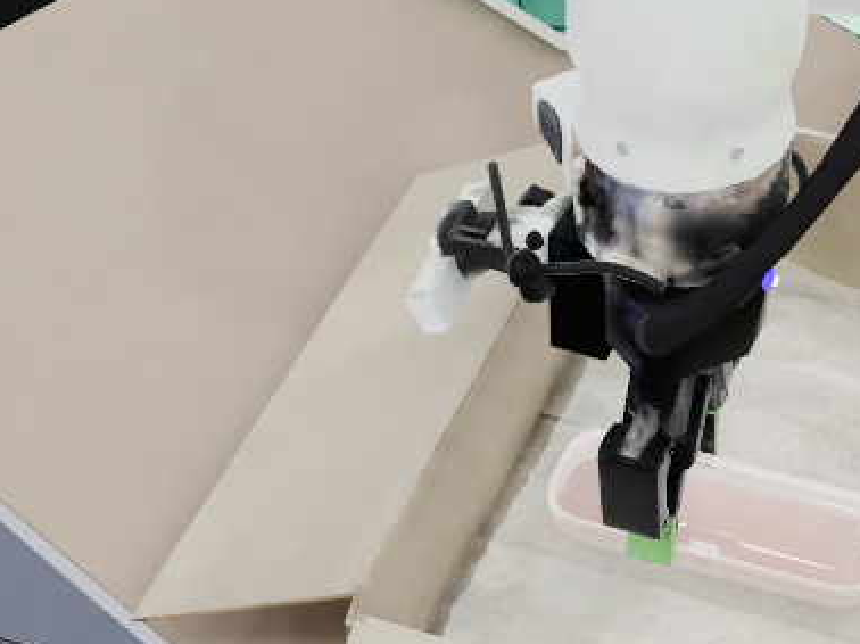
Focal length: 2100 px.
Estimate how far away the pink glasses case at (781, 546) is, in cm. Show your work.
Physical size: about 5.7 cm
Edges: (770, 591), (799, 477)
Apparent size = sqrt((799 - 770)^2 + (591 - 477)^2) = 118 px
Distance from the camera = focal length * physical size / apparent size = 2100 * 5.7 / 118 = 101.4 cm
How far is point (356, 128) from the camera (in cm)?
122.3
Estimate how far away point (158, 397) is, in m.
1.077
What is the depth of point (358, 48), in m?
1.273
